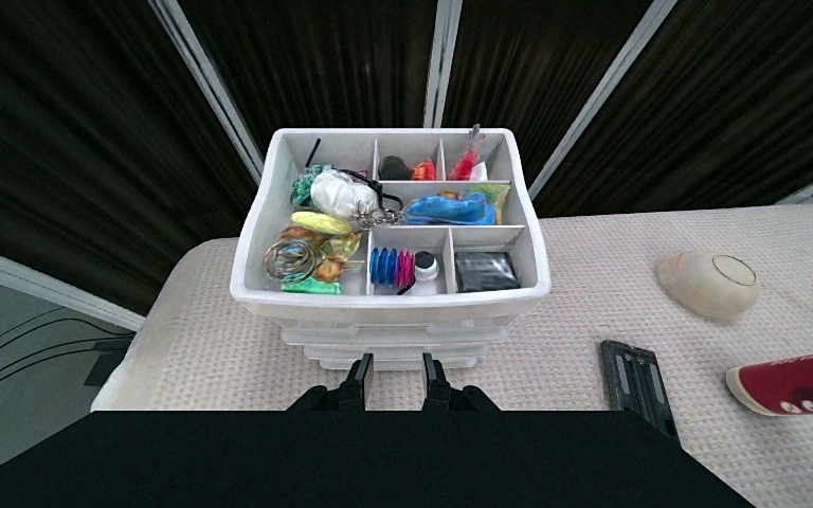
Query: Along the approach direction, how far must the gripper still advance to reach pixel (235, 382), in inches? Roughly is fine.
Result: 5in
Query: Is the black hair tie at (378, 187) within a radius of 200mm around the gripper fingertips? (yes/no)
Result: Yes
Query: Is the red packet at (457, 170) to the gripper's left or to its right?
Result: Right
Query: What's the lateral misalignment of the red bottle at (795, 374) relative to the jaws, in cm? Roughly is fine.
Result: Right 42cm
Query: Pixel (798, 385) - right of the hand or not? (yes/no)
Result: Yes
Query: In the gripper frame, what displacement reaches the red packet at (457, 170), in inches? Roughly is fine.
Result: Right 2in / up 6in / forward 1in
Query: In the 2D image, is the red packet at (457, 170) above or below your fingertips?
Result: Above
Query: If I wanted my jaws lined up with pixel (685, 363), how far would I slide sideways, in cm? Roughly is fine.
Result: Right 39cm
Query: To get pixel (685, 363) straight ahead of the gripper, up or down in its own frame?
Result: Down
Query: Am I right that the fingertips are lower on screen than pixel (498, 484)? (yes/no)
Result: No
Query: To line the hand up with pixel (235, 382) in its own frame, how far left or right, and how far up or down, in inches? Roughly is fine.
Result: Left 9in / down 4in
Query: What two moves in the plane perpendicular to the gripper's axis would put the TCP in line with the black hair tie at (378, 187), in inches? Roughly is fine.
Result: Left 1in / up 6in
